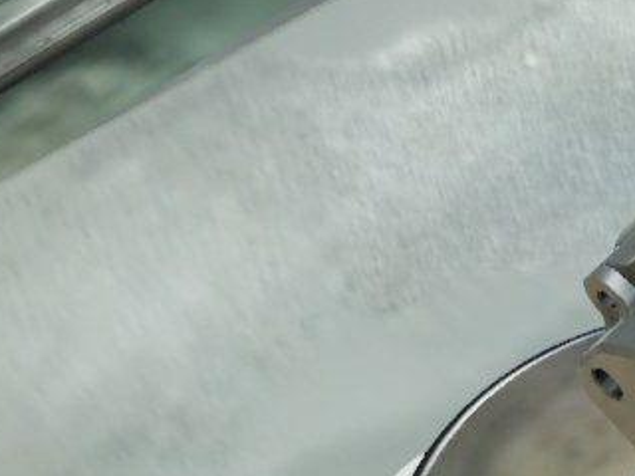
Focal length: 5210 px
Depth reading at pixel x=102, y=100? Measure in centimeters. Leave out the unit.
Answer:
108.7
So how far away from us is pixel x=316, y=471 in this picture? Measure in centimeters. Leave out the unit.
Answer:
102.7
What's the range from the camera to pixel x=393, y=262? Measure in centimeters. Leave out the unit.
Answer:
105.5
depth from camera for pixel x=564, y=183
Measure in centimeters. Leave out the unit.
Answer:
106.2
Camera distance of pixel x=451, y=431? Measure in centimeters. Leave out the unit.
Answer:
93.1
